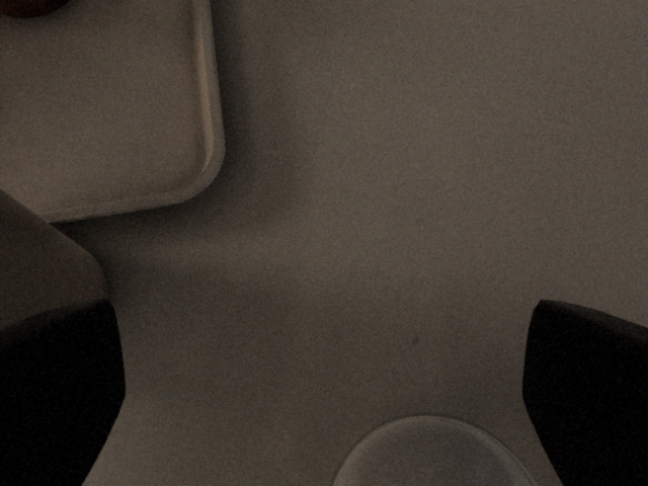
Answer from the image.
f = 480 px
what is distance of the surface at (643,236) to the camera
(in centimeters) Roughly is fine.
23 cm
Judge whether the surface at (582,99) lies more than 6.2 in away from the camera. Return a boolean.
true
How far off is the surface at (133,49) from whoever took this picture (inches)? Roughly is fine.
11 in
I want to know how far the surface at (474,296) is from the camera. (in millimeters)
226 mm
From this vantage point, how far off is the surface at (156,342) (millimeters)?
228 mm
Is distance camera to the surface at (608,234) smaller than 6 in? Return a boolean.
false
